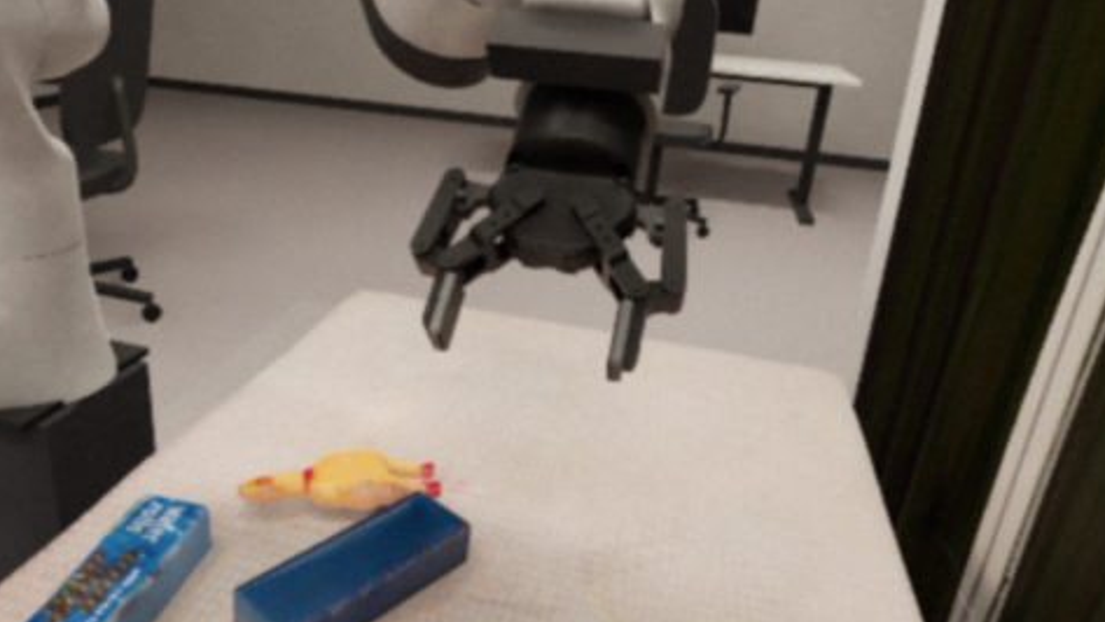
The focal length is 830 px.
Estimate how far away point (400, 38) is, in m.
0.554
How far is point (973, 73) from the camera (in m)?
1.198
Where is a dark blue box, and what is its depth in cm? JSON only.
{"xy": [363, 583], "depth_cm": 52.8}
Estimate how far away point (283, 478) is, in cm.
63.6
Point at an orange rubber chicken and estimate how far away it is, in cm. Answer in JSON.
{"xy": [356, 468], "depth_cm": 63.8}
